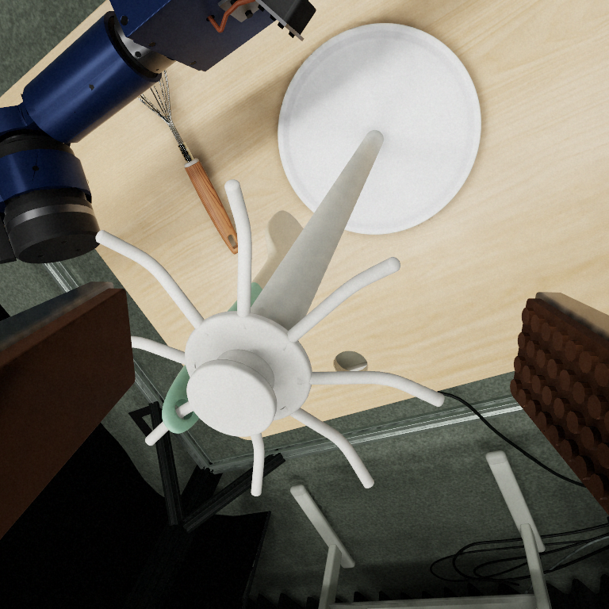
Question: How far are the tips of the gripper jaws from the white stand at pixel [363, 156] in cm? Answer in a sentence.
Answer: The gap from the gripper tips to the white stand is around 29.5 cm.

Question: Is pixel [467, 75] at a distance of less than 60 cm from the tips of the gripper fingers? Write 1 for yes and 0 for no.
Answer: 1

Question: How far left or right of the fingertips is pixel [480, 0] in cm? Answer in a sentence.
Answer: Laterally, pixel [480, 0] lies away from the gripper tips by 13.9 cm right.

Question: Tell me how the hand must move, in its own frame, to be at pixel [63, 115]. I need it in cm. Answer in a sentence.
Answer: Reaching pixel [63, 115] means the fingers travel 18.0 cm left, 6.4 cm up and 23.7 cm forward.

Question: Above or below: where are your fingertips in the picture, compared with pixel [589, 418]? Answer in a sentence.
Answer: In the picture, the fingertips are above pixel [589, 418].

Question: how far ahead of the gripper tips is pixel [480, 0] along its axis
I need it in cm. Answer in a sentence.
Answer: Along the gripper's pointing direction, pixel [480, 0] lies ahead of the fingertips by 38.8 cm.

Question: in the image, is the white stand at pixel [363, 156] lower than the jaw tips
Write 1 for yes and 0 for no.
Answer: 0.

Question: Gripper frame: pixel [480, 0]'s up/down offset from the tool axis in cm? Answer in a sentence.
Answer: Looking through the wrist camera, the vertical separation between the gripper's forward line and pixel [480, 0] is 17.3 cm up.

